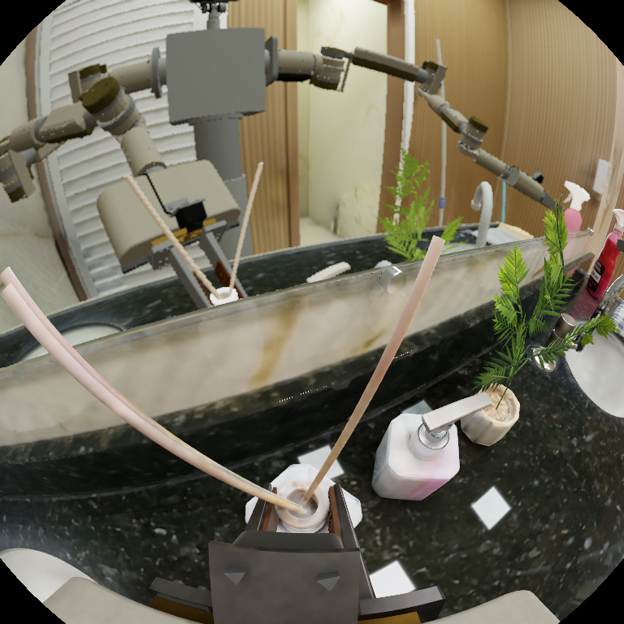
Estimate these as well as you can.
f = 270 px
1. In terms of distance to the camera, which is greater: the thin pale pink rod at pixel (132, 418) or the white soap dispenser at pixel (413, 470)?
The white soap dispenser
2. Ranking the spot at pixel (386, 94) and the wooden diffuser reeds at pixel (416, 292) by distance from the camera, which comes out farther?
The spot at pixel (386, 94)
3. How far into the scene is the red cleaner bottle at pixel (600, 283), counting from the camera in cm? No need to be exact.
44cm
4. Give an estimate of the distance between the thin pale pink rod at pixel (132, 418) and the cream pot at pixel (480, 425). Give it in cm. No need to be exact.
29cm
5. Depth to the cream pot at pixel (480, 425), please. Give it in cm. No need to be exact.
22cm
